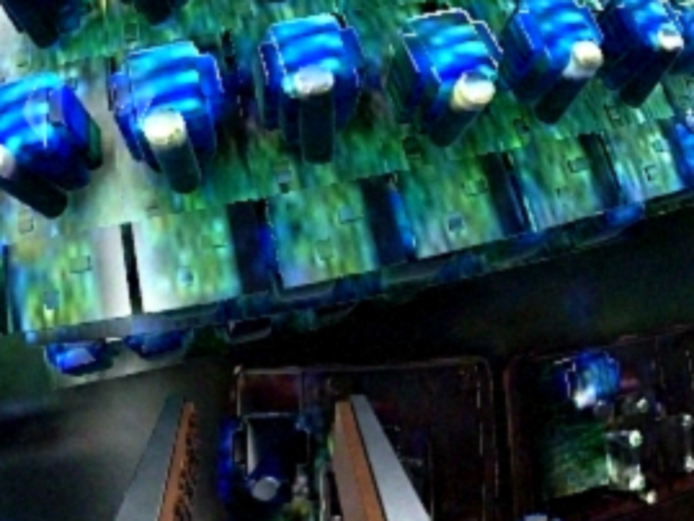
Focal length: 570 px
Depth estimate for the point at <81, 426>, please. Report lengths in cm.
about 19.4 centimetres
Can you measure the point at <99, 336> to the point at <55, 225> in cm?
about 3.7 centimetres
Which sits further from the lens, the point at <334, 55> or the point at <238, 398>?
the point at <238, 398>
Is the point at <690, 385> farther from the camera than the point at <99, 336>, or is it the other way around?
the point at <690, 385>
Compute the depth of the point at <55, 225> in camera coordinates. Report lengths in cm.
about 11.3 centimetres
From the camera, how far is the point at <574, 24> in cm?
about 11.5 centimetres
